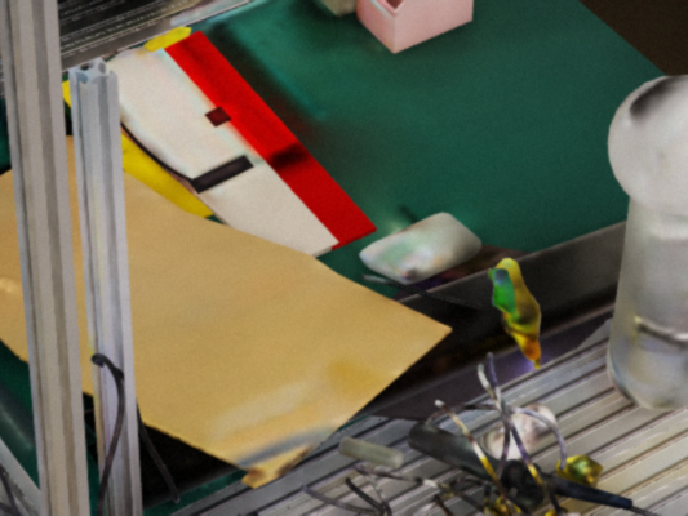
### Distance of the cardboard sheet at pixel (267,372) from the lens?
About 2.28 meters.

### Checking: how far is the spot at (220,67) from my camera right now?
2.71 meters.

### Range to the whitish rounded block at pixel (422,247)?
About 2.44 meters.

